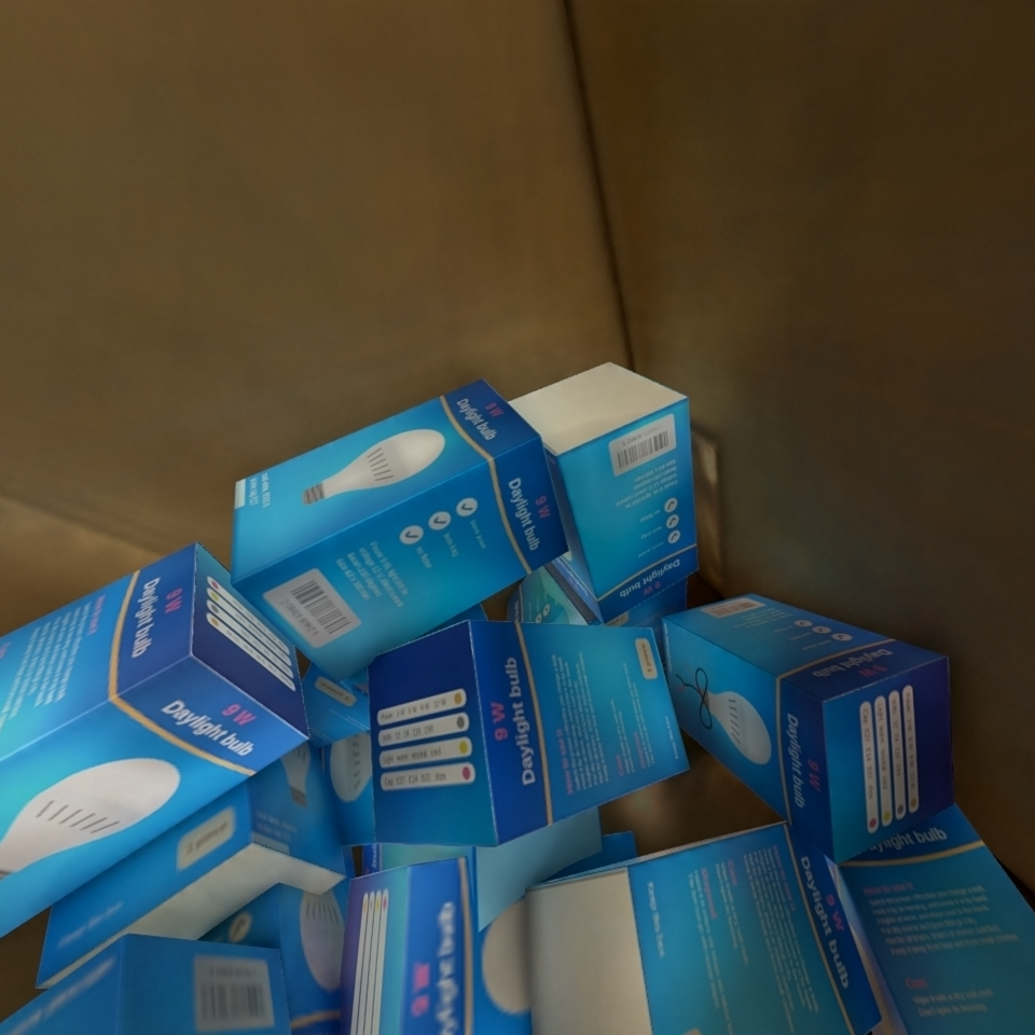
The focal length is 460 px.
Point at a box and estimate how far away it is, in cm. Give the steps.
Pixel: (477, 469)
Edge pixels: (250, 603), (541, 437)
Size in pixels = √((541 − 250)² + (603 − 437)²) = 335 px
Real size ≈ 10.9 cm
Depth = focal length × real size / size in pixels = 460 × 10.9 / 335 = 15.0 cm
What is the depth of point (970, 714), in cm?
19.9
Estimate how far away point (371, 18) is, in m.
0.143
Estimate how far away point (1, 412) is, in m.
0.159
